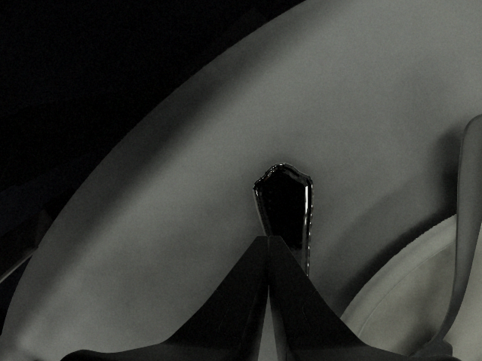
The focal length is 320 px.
- Check which is nearer my gripper tips — the surface at (375, 29) or the surface at (332, 133). Format: JSON
- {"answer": "surface at (332, 133)"}
